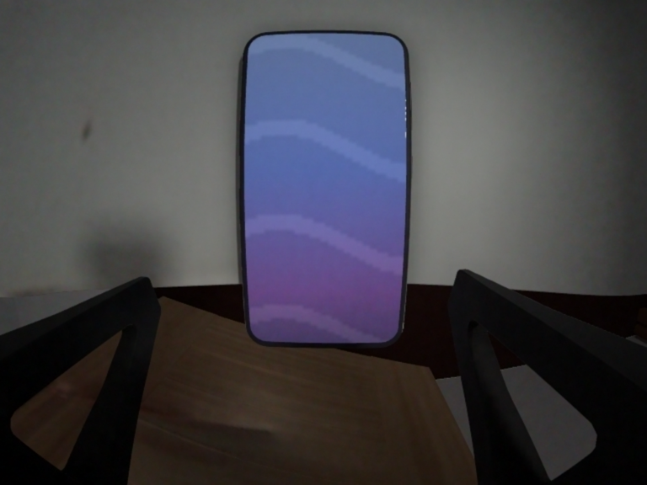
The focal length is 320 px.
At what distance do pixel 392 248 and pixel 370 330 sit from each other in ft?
0.120

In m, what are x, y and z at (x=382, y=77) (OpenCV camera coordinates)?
(0.023, -0.066, 0.115)

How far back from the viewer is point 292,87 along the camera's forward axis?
0.116 metres

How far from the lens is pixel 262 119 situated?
11.9 centimetres

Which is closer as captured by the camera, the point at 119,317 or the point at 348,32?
the point at 119,317

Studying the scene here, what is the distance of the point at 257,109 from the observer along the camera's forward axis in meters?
0.118

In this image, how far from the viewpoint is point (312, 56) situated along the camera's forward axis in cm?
11.4

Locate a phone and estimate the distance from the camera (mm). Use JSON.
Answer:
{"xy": [343, 119], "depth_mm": 119}

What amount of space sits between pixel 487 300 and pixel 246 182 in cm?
9.6

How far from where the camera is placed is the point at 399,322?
0.133m

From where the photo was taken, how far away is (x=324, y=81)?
0.116 meters

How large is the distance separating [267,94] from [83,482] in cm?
14.3

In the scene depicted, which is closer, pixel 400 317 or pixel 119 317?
pixel 119 317

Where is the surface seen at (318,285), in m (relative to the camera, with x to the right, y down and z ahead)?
(-0.002, 0.017, 0.130)

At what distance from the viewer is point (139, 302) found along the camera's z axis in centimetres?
7.8

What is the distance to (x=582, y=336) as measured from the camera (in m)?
0.039

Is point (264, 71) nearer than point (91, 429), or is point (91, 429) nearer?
point (91, 429)

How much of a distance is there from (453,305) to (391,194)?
0.054 metres
